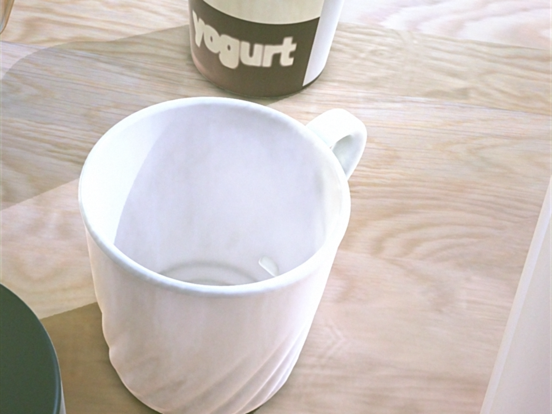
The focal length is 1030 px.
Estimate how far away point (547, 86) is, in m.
0.51
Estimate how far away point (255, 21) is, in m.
0.44
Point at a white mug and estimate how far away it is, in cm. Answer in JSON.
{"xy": [244, 276], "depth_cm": 39.5}
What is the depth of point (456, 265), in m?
0.42
